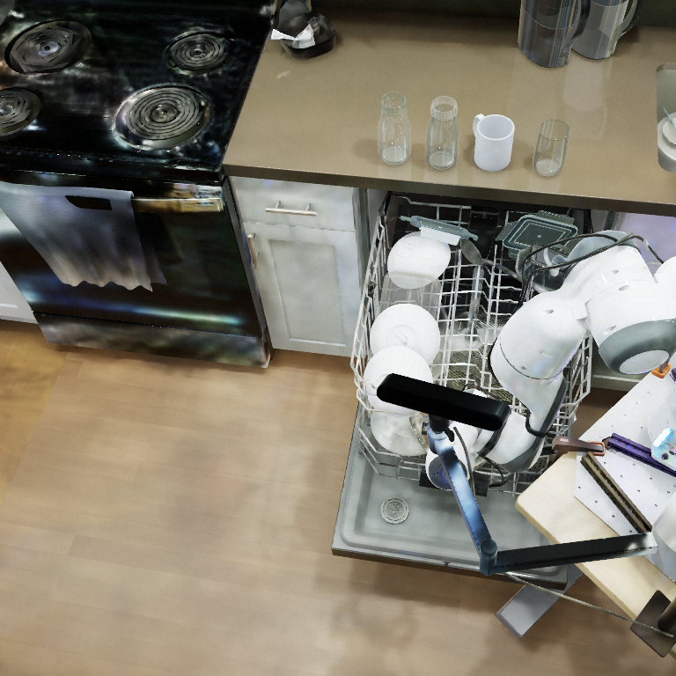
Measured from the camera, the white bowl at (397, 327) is 1.96 m away.
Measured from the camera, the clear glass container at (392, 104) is 1.88 m away.
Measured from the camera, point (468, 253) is 2.14 m away.
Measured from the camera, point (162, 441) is 2.63 m away.
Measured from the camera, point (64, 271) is 2.31 m away.
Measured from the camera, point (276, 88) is 2.14 m away.
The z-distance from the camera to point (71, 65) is 2.23 m.
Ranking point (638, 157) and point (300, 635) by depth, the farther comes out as point (300, 635).
